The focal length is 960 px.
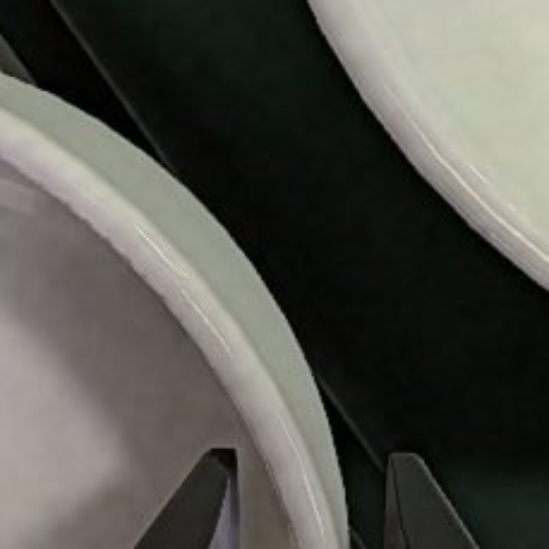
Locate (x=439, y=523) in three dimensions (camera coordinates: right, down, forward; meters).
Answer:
(0.015, 0.022, 0.089)

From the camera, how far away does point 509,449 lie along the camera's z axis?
0.139 metres

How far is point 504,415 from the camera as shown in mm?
137

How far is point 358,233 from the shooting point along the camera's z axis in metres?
0.133

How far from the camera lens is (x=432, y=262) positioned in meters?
0.131

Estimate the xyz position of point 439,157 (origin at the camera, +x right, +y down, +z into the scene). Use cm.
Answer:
(1.3, -0.9, 7.3)

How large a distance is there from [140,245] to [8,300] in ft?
0.215

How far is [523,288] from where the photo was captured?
5.08 inches

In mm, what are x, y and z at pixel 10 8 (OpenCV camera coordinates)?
(-40, -41, 144)

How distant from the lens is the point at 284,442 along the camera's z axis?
88 millimetres

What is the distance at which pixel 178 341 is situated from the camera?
0.134 meters

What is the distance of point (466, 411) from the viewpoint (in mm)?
139

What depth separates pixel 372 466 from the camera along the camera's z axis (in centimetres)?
15.6
